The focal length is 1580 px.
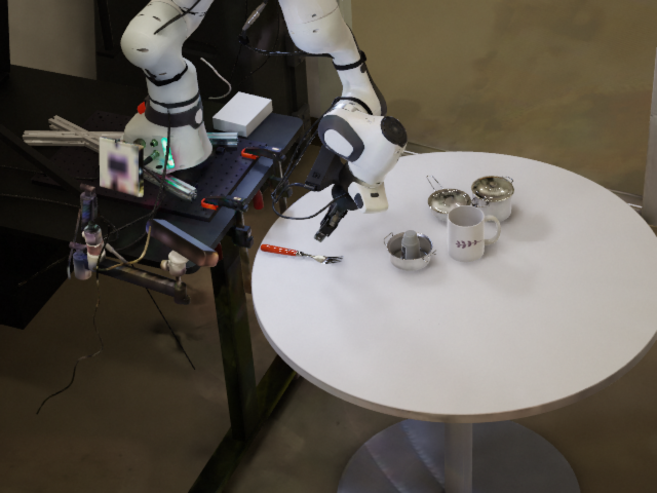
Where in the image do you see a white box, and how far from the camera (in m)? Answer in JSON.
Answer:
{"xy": [244, 122], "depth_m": 3.703}

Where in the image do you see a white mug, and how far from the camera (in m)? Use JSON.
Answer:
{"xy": [462, 241], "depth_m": 3.449}

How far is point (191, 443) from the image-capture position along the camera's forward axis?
4.12m

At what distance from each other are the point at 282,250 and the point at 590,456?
1.05m

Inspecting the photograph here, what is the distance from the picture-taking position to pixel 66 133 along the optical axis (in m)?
3.70

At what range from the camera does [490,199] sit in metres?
3.54

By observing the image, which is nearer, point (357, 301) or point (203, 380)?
point (357, 301)

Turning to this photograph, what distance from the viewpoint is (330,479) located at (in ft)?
13.10

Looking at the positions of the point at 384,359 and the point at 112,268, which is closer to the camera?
the point at 112,268

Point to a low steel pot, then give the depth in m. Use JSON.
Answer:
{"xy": [393, 249], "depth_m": 3.517}

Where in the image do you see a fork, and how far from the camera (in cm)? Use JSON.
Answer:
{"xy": [276, 249], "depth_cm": 353.4}

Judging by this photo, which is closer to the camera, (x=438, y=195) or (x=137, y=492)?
(x=438, y=195)

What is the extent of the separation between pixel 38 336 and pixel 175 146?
1.20 metres

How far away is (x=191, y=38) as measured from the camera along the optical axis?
181.32 inches

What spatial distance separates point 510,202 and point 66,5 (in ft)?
6.09

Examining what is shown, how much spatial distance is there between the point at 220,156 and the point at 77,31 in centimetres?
147.0

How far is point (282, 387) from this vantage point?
4175 mm

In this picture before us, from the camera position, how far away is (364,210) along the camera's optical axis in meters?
3.29

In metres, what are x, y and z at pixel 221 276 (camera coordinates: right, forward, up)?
(-0.251, 3.690, -0.071)

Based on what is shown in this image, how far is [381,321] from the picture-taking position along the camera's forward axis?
3.34 metres

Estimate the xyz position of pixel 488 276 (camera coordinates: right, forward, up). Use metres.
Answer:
(0.348, 3.440, -0.066)
